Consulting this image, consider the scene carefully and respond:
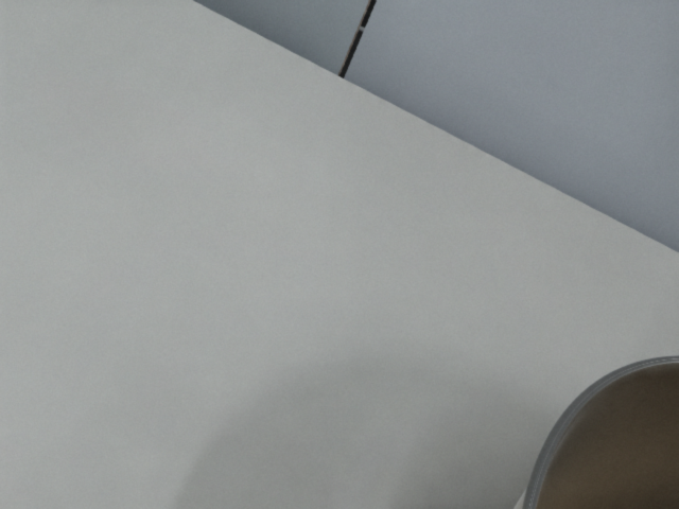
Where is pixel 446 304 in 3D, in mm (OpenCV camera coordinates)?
(53, 25, 363)

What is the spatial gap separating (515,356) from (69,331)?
20.6cm

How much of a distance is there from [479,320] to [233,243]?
12.8cm

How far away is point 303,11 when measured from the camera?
17.77 inches

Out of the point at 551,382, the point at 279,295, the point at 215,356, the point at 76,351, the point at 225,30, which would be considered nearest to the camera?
the point at 76,351

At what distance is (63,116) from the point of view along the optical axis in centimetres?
35.3

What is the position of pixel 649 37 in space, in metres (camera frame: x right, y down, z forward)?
(0.170, -0.119, 0.397)

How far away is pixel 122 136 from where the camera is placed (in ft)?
1.176

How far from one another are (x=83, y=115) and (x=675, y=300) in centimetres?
35.1

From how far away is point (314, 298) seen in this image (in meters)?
0.335

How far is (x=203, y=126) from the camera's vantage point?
0.385 meters

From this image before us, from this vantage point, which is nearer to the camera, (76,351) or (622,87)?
(76,351)

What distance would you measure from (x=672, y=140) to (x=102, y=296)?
1.097 feet

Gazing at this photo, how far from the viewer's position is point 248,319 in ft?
1.028

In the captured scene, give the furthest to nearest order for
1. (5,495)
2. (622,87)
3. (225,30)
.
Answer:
(225,30), (622,87), (5,495)

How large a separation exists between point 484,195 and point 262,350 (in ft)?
0.629

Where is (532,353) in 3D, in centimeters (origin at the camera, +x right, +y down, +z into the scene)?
(9.6, 5.0, 36.2)

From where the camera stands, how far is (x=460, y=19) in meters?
0.423

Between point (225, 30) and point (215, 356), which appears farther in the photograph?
point (225, 30)

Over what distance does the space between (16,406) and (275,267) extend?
128 mm

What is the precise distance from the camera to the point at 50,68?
1.219ft

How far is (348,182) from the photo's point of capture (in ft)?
1.304

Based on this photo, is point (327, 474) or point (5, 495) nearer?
point (5, 495)
